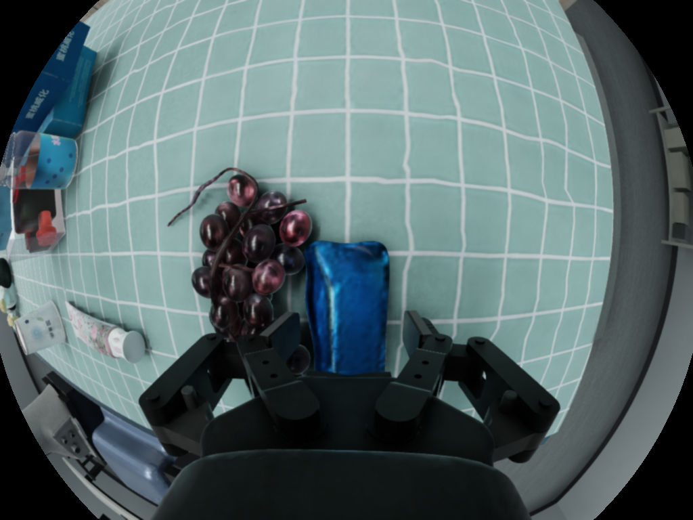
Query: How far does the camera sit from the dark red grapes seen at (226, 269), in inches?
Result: That's 5.6in.
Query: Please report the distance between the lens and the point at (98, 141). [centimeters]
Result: It's roughly 14.6cm from the lens.
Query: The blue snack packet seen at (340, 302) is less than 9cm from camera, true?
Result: nope
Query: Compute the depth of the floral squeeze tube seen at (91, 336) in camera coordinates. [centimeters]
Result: It's 14.8cm away.
